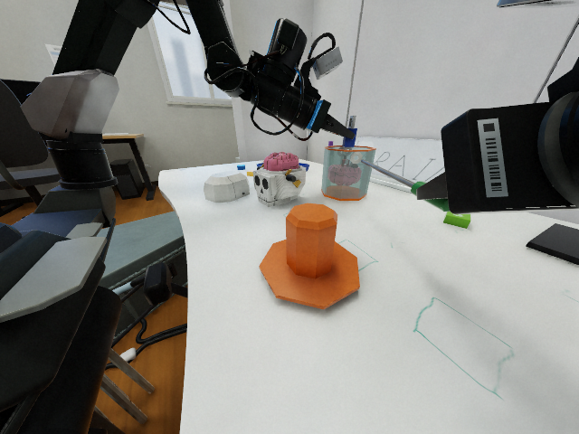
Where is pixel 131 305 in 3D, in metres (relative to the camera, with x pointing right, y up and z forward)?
(-0.675, -0.377, 0.747)

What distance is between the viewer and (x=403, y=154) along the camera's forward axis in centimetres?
45.8

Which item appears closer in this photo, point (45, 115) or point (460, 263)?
point (460, 263)

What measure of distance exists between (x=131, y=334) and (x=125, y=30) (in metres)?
1.024

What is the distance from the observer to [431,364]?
0.118m

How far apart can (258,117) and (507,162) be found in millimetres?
901

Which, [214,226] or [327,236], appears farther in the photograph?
[214,226]

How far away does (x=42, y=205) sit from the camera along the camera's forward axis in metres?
0.340

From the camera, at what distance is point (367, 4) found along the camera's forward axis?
476mm

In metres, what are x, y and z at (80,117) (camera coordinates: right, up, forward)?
(-0.393, 0.188, 0.329)

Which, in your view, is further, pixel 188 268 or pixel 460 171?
pixel 188 268

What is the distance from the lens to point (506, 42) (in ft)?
1.004

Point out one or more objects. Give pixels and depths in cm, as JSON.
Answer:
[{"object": "skull", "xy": [285, 189], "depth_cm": 33.5}, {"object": "rod", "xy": [391, 174], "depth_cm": 22.9}, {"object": "orange hat-shaped lid", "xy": [313, 257], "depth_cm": 16.2}, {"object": "jar", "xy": [342, 186], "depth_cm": 36.3}, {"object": "skullcap", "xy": [218, 190], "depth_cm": 36.6}]

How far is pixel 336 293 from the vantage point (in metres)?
0.158

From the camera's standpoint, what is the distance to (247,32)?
68.4 centimetres

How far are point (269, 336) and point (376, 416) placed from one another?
3.02 inches

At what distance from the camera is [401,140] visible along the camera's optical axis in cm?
47.0

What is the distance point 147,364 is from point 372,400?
917 mm
